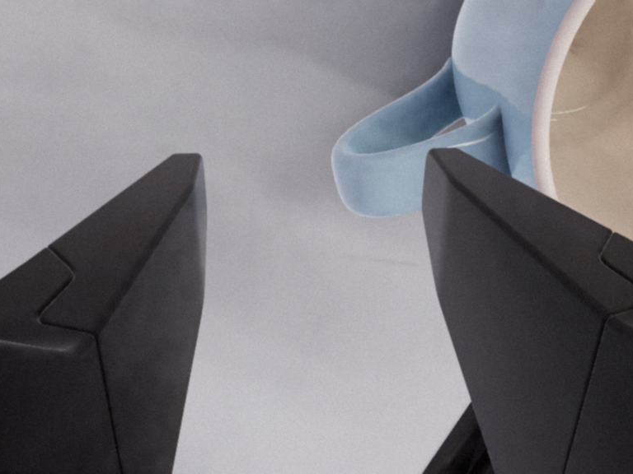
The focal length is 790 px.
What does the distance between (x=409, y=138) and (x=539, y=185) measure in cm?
6.4

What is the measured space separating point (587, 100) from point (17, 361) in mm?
234

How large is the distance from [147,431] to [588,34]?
210 mm

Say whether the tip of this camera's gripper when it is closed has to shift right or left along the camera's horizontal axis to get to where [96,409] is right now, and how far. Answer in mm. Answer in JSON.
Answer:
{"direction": "left", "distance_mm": 17}

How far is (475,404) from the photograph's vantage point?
0.316 feet

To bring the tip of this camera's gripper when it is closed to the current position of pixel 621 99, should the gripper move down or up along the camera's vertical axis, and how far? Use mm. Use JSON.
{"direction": "up", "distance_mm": 36}

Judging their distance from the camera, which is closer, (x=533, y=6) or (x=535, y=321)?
(x=535, y=321)

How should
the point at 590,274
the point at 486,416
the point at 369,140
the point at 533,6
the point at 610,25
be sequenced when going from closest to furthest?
the point at 590,274 → the point at 486,416 → the point at 533,6 → the point at 369,140 → the point at 610,25

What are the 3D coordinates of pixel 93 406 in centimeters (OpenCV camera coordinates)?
(-1.8, 1.3, 6.2)

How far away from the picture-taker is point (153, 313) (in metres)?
0.079

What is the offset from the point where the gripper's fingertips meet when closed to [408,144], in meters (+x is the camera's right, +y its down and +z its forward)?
(0.025, -0.017, 0.095)

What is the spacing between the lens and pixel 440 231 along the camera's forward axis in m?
0.103

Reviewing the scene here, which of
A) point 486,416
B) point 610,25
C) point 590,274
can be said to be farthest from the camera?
point 610,25

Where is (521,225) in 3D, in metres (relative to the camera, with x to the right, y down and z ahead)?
(0.021, -0.001, 0.082)

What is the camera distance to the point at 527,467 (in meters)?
0.083

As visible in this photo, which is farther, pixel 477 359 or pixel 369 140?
pixel 369 140

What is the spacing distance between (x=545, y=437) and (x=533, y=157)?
7.9cm

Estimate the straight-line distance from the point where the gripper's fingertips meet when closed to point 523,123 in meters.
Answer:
0.055

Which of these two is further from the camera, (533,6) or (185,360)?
(533,6)

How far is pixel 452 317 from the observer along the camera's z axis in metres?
0.101

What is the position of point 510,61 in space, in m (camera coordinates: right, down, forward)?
(0.039, -0.035, 0.158)

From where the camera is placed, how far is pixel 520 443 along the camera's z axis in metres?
0.084

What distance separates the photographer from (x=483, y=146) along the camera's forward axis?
0.163 m

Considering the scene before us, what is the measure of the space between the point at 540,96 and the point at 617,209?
7.9cm

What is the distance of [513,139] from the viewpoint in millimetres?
156

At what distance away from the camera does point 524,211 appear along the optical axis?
8.6cm
